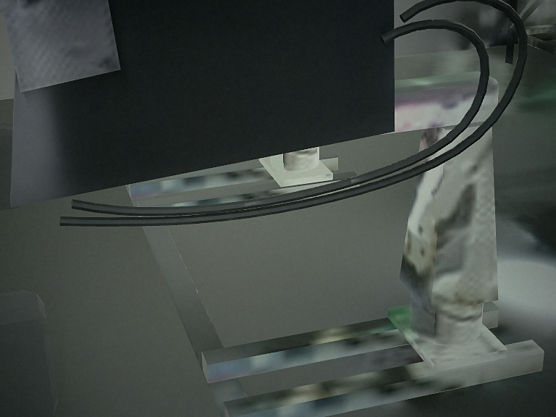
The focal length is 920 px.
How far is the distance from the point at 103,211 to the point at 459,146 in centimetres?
23.4

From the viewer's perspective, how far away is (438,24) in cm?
56.3

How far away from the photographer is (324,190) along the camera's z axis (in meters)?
0.58

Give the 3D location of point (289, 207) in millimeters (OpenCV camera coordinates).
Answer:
(7, -1, 581)

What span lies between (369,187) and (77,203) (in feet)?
0.61

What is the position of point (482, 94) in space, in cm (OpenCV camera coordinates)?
(13.2, -7.4, 59.1)

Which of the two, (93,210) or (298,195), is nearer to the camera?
(93,210)

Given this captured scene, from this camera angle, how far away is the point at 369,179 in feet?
1.94

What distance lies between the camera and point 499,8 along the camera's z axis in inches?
22.50

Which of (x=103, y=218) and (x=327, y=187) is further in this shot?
(x=327, y=187)

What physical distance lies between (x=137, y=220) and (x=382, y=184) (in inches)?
6.30

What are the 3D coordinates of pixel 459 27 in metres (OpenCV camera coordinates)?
(0.112, -0.112, 0.568)

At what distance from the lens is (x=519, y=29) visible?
581 millimetres

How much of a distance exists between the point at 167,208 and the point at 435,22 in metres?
0.20

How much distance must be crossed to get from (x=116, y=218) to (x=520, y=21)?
0.921 ft

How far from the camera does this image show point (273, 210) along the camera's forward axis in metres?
0.58

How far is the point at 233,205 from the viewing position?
0.57m

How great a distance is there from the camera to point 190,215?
1.855ft

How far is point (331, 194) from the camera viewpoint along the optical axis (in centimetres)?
58.9

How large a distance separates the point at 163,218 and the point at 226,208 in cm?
3.9
